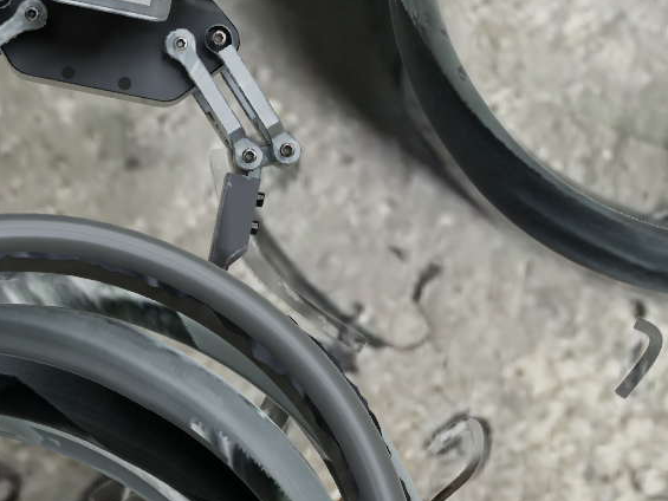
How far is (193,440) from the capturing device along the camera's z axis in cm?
177.6

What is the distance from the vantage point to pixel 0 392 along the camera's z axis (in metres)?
1.78

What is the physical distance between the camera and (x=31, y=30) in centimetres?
176.6

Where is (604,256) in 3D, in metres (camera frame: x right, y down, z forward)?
(0.099, 0.002, 1.887)

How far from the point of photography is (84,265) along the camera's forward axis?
1663 millimetres

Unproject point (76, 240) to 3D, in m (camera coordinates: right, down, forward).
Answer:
(-0.083, -0.003, 1.658)

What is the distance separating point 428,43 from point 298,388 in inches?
11.20

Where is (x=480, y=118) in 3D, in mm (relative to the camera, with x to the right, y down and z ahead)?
(54, -48, 1892)

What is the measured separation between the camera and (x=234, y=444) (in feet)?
5.74

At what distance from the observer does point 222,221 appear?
1775 millimetres

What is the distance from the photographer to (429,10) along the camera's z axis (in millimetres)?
1911

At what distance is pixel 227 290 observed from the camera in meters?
1.66

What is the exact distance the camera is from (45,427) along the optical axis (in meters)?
1.82

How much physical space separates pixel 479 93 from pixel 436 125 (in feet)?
0.07
